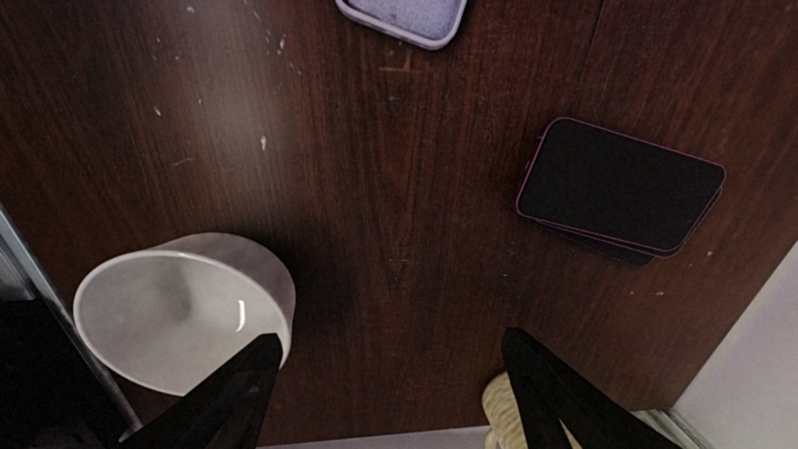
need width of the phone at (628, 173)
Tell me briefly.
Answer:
roughly 7.2cm
